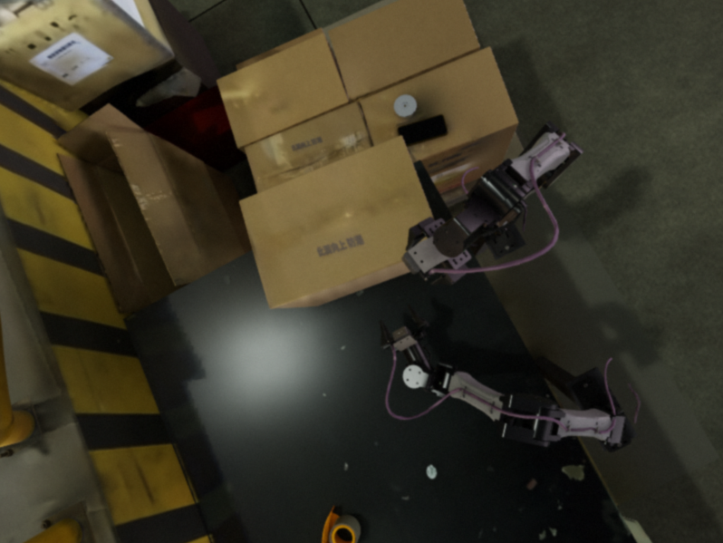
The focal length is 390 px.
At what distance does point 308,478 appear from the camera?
4.156 ft

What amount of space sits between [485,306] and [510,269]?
2.564 ft

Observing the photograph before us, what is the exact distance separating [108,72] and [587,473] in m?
2.186

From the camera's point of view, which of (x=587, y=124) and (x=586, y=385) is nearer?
(x=586, y=385)

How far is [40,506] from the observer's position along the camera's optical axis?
1.148 meters

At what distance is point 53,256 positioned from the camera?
1318 millimetres

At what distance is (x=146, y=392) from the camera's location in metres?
1.383

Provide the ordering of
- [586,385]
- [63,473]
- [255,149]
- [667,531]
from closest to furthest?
1. [586,385]
2. [63,473]
3. [255,149]
4. [667,531]

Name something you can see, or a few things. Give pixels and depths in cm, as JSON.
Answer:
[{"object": "closed carton", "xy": [345, 253], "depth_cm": 93.6}, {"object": "open brown carton", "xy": [134, 217], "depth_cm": 175.4}]

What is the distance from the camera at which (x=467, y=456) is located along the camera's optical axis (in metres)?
1.163

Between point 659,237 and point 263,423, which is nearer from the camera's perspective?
point 263,423

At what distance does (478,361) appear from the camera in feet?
3.836

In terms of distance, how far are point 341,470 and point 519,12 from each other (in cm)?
226.8

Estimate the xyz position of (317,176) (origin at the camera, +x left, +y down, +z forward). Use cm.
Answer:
(10.3, -23.8, 96.4)

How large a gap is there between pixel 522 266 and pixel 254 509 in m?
1.475

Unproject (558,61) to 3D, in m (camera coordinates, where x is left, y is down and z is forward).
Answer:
(-1.014, -1.078, 1.858)

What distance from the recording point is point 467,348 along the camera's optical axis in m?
1.179

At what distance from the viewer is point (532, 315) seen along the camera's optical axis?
5.987 ft
